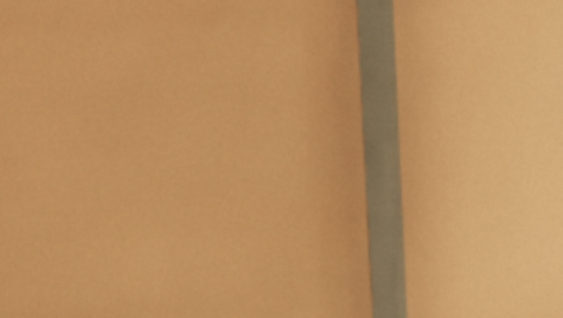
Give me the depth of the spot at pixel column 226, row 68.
9.2 cm.
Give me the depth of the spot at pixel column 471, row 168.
9.5 cm.
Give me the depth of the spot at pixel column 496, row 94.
9.3 cm.
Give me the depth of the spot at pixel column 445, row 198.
9.5 cm.
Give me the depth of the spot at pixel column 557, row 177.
9.5 cm.
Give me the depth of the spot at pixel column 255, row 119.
9.3 cm.
